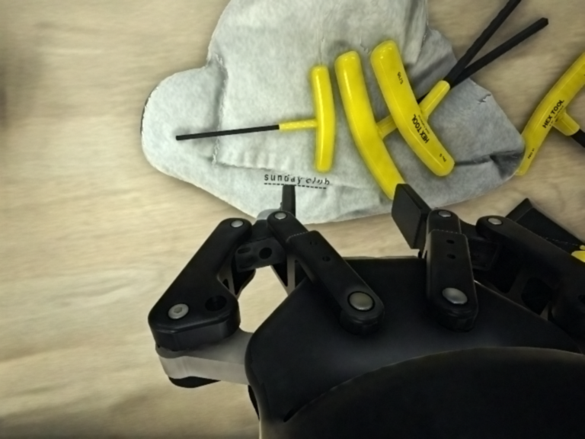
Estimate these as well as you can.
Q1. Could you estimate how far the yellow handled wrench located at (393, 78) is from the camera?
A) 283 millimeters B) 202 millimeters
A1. B

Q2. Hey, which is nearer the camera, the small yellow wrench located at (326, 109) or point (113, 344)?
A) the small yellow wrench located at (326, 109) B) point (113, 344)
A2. A

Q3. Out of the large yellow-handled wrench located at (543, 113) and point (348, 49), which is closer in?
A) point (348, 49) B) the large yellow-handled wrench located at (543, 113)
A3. A

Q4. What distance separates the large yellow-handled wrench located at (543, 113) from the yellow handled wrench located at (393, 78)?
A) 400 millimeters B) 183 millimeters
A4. B

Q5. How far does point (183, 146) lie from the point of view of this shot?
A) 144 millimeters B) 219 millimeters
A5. B

